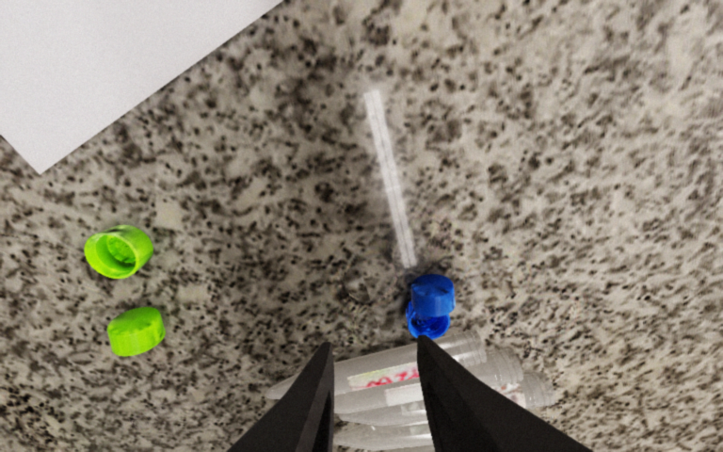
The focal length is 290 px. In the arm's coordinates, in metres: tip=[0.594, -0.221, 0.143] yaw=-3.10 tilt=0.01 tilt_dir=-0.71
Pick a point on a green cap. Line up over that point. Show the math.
Green cap: pixel (133, 328)
Where the gripper would land: (368, 282)
Offset right in the picture ≈ -0.108 m
Offset up in the picture ≈ -0.006 m
Picture right, in the arm's axes = (cos(yaw), sin(yaw)) = (cos(-3.10), sin(-3.10)) = (-0.999, -0.042)
Picture up, in the arm's axes = (-sin(yaw), cos(yaw)) = (0.042, -0.999)
Move = offset right × picture right + offset up × picture up = -0.108 × (-0.999, -0.042) + (-0.006) × (0.042, -0.999) = (0.108, 0.011) m
New position = tip + move = (0.594, -0.221) + (0.108, 0.011) = (0.702, -0.210) m
Length of the move = √(0.108² + 0.011²) = 0.109 m
Lined up to begin with (within 0.02 m)? 0.109 ≥ 0.02, so no
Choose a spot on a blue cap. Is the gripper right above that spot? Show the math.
Blue cap: pixel (428, 303)
Where the gripper would land: (368, 282)
Offset right in the picture ≈ 0.026 m
Offset up in the picture ≈ 0.000 m
Picture right, in the arm's axes = (cos(yaw), sin(yaw)) = (cos(-3.10), sin(-3.10)) = (-0.999, -0.042)
Picture up, in the arm's axes = (-sin(yaw), cos(yaw)) = (0.042, -0.999)
Move = offset right × picture right + offset up × picture up = 0.026 × (-0.999, -0.042) + 0.000 × (0.042, -0.999) = (-0.026, -0.001) m
New position = tip + move = (0.594, -0.221) + (-0.026, -0.001) = (0.568, -0.222) m
Length of the move = √((-0.026)² + (-0.001)²) = 0.026 m
Lined up (within 0.02 m)? 0.026 ≥ 0.02, so no
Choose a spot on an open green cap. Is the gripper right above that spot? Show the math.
Open green cap: pixel (120, 249)
Where the gripper would land: (368, 282)
Offset right in the picture ≈ -0.114 m
Offset up in the picture ≈ 0.028 m
Picture right, in the arm's axes = (cos(yaw), sin(yaw)) = (cos(-3.10), sin(-3.10)) = (-0.999, -0.042)
Picture up, in the arm's axes = (-sin(yaw), cos(yaw)) = (0.042, -0.999)
Move = offset right × picture right + offset up × picture up = -0.114 × (-0.999, -0.042) + 0.028 × (0.042, -0.999) = (0.115, -0.023) m
New position = tip + move = (0.594, -0.221) + (0.115, -0.023) = (0.709, -0.244) m
Length of the move = √(0.115² + (-0.023)²) = 0.117 m
Lined up (within 0.02 m)? 0.117 ≥ 0.02, so no
